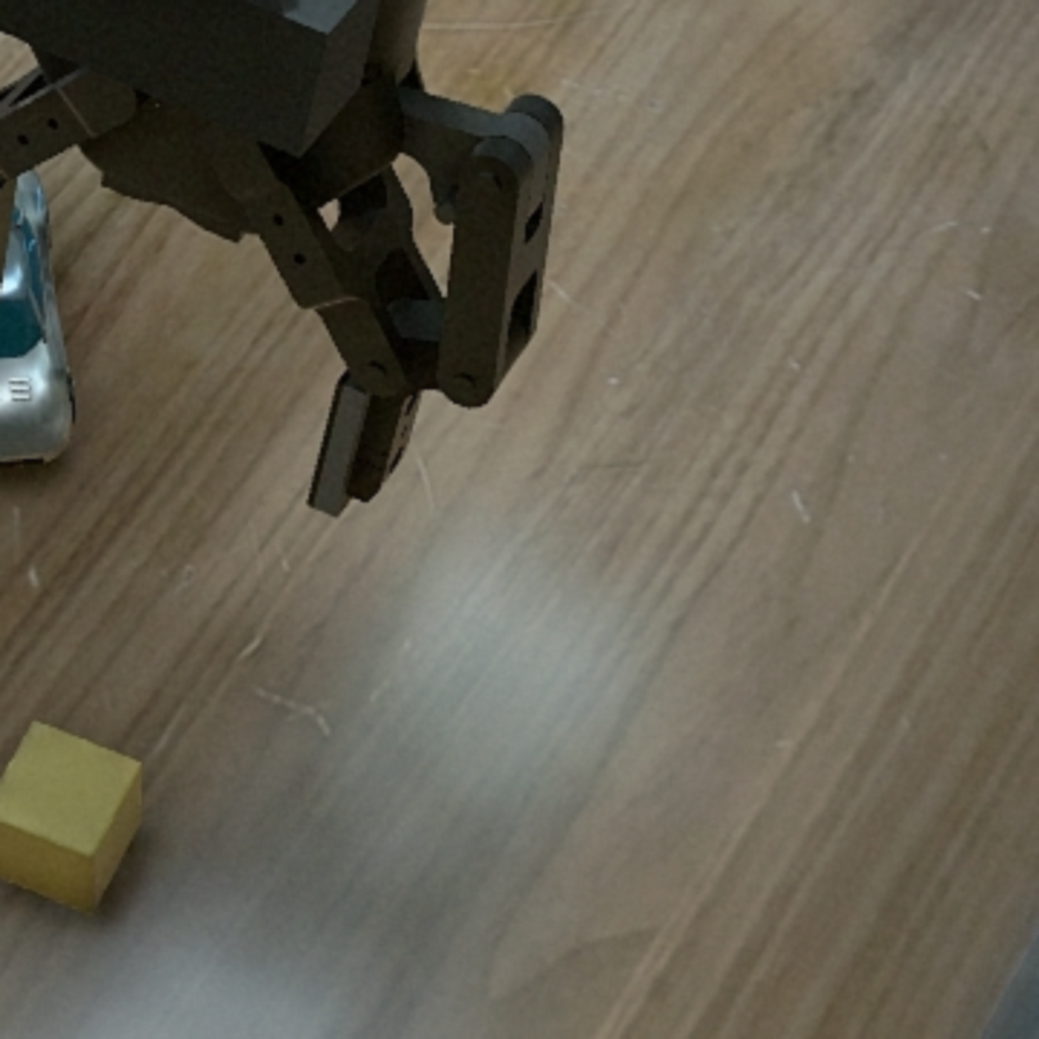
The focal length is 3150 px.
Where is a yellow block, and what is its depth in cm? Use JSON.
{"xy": [53, 803], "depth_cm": 66.7}
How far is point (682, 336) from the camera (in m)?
0.776
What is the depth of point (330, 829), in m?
0.694
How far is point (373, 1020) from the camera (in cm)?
66.7
